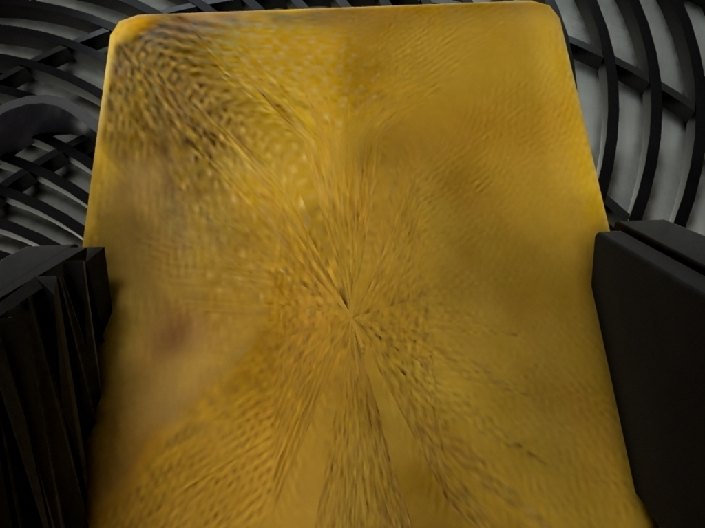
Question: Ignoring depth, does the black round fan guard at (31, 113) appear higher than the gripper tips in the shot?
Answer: yes

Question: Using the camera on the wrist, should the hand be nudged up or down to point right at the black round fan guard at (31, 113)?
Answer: up

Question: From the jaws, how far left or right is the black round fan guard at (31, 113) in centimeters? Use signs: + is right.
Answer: -7.7

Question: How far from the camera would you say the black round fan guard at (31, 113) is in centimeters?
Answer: 15.6

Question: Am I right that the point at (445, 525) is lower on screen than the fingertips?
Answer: yes

